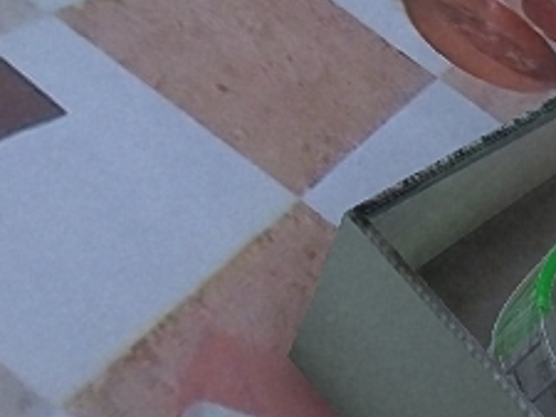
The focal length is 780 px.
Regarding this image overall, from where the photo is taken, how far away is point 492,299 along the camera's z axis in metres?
0.15

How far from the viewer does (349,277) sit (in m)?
0.12

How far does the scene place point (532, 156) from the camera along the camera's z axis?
155mm

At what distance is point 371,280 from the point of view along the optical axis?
4.40 inches

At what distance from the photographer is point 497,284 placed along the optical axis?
0.15 metres

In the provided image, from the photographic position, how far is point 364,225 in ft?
0.36

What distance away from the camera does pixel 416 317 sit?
107mm
